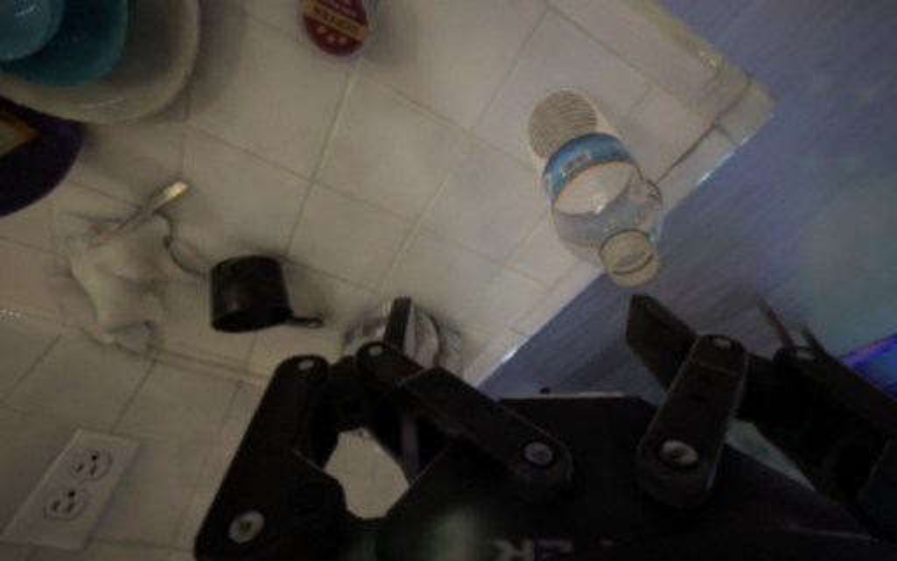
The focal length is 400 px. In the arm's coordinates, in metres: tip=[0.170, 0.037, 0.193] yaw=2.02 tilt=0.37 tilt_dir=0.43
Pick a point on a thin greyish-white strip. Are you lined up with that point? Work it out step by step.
Thin greyish-white strip: pixel (118, 230)
Where the gripper would land: (479, 107)
Offset right in the image ≈ -0.351 m
Offset up in the image ≈ -0.105 m
Image right, in the arm's axes = (cos(yaw), sin(yaw)) = (cos(2.02), sin(2.02)) = (-0.434, 0.901)
Image up, in the arm's axes = (-sin(yaw), cos(yaw)) = (-0.901, -0.434)
Move = offset right × image right + offset up × image up = -0.351 × (-0.434, 0.901) + (-0.105) × (-0.901, -0.434) = (0.247, -0.271) m
Target = tip + move = (0.170, 0.037) + (0.247, -0.271) = (0.417, -0.234) m
Length of the move = √(0.247² + (-0.271)²) = 0.367 m
Lined up (within 0.02 m)? 0.367 ≥ 0.02, so no
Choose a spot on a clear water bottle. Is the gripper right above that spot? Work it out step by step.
Clear water bottle: pixel (580, 153)
Where the gripper would land: (479, 107)
Offset right in the image ≈ 0.054 m
Offset up in the image ≈ 0.014 m (measured parallel to the ground, though from here the point appears below the landing spot)
Image right, in the arm's axes = (cos(yaw), sin(yaw)) = (cos(2.02), sin(2.02)) = (-0.434, 0.901)
Image up, in the arm's axes = (-sin(yaw), cos(yaw)) = (-0.901, -0.434)
Move = offset right × image right + offset up × image up = 0.054 × (-0.434, 0.901) + 0.014 × (-0.901, -0.434) = (-0.036, 0.043) m
Target = tip + move = (0.170, 0.037) + (-0.036, 0.043) = (0.134, 0.080) m
Length of the move = √((-0.036)² + 0.043²) = 0.056 m
Lined up (within 0.02 m)? 0.056 ≥ 0.02, so no
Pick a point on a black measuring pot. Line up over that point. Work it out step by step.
Black measuring pot: pixel (246, 304)
Where the gripper would land: (479, 107)
Offset right in the image ≈ -0.223 m
Offset up in the image ≈ -0.153 m
Image right, in the arm's axes = (cos(yaw), sin(yaw)) = (cos(2.02), sin(2.02)) = (-0.434, 0.901)
Image up, in the arm's axes = (-sin(yaw), cos(yaw)) = (-0.901, -0.434)
Move = offset right × image right + offset up × image up = -0.223 × (-0.434, 0.901) + (-0.153) × (-0.901, -0.434) = (0.235, -0.135) m
Target = tip + move = (0.170, 0.037) + (0.235, -0.135) = (0.405, -0.098) m
Length of the move = √(0.235² + (-0.135)²) = 0.271 m
Already lined up (within 0.02 m)? 0.271 ≥ 0.02, so no
